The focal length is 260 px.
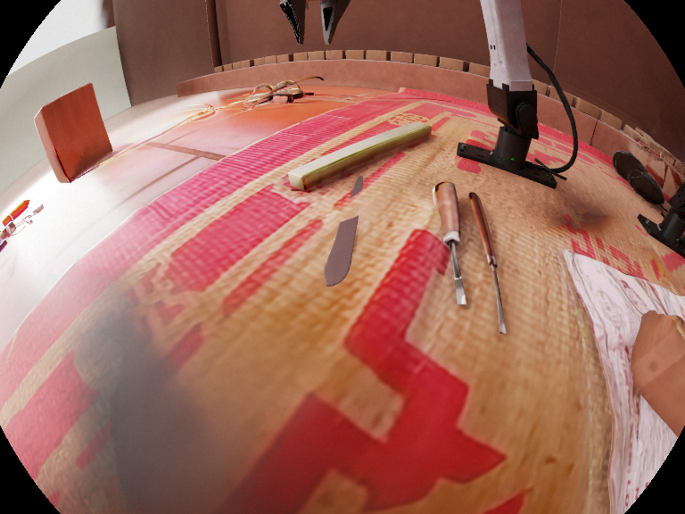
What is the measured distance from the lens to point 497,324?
17.8 cm

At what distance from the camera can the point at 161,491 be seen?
0.291 feet

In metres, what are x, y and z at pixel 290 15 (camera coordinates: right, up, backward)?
(-0.072, 0.332, -0.249)

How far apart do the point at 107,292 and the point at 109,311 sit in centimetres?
3.3

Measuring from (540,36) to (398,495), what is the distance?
1.519 meters

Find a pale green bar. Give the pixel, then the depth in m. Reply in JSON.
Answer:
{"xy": [395, 141], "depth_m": 0.403}

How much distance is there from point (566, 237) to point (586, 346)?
0.166 meters

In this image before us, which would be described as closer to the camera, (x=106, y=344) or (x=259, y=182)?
(x=106, y=344)

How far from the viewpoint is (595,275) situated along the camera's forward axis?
199mm

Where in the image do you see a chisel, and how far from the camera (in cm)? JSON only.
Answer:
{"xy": [447, 199], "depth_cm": 26.8}

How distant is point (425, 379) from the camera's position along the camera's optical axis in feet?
0.503

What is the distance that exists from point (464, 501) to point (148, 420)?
0.687 feet

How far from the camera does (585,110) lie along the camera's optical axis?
1.913ft

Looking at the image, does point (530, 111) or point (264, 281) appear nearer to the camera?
point (264, 281)

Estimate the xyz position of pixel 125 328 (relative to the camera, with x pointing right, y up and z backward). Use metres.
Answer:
(-0.197, -0.065, -0.175)

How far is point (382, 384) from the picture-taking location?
0.150 m

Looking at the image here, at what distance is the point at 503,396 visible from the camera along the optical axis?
0.446 feet

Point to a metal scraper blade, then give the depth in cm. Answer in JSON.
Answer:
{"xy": [345, 241], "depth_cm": 24.9}

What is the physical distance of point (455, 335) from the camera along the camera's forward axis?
0.175 metres

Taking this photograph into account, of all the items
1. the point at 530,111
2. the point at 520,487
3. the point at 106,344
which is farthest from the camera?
the point at 530,111
